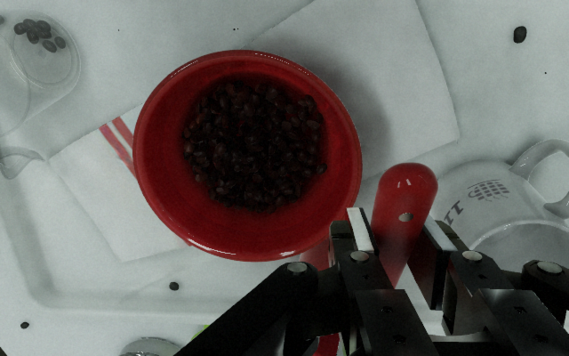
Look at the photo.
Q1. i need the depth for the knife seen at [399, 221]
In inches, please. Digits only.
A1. 5.2

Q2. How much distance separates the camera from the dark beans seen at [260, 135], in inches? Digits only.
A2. 13.2

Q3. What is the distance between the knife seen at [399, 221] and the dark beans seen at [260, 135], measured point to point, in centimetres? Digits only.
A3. 21.5

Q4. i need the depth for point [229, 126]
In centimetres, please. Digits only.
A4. 33.7

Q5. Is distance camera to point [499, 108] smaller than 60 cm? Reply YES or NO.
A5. YES

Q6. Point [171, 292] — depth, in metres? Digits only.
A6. 0.435

